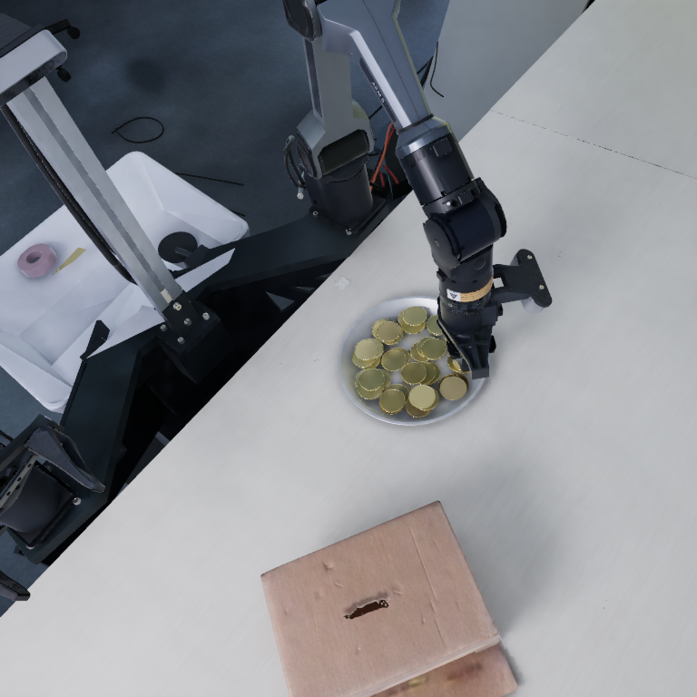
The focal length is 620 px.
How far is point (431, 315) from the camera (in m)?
0.864
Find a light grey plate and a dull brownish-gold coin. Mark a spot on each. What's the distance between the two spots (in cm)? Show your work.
Light grey plate: at (365, 321), depth ≈ 86.5 cm
Dull brownish-gold coin: at (449, 386), depth ≈ 79.0 cm
Gap across the image ≈ 13.7 cm
Depth gap = 86.5 - 79.0 = 7.5 cm
Straight-line distance = √(gap across the image² + depth gap²) = √(13.7² + 7.5²) = 15.6 cm
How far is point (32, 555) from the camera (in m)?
0.751
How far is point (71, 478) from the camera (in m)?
0.799
